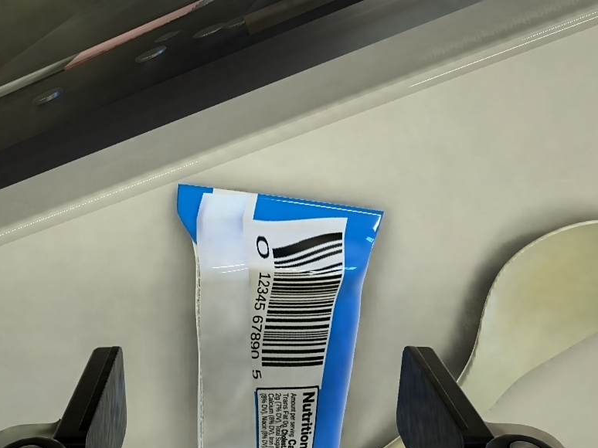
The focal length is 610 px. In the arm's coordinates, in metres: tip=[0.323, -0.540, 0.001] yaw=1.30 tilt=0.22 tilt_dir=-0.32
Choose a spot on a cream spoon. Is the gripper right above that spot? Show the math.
Cream spoon: at (562, 304)
Where the gripper would land: (259, 355)
Error right in the image ≈ 0.081 m
Error up in the image ≈ 0.004 m
Image right, in the arm's axes = (cos(yaw), sin(yaw)) = (cos(1.30), sin(1.30)) = (0.267, 0.964)
Image up, in the arm's axes = (-sin(yaw), cos(yaw)) = (-0.964, 0.267)
Move = error right × image right + error up × image up = 0.081 × (0.267, 0.964) + 0.004 × (-0.964, 0.267) = (0.018, 0.079) m
Target = tip + move = (0.323, -0.540) + (0.018, 0.079) = (0.341, -0.461) m
Length of the move = √(0.018² + 0.079²) = 0.081 m
Lined up (within 0.02 m)? 0.081 ≥ 0.02, so no
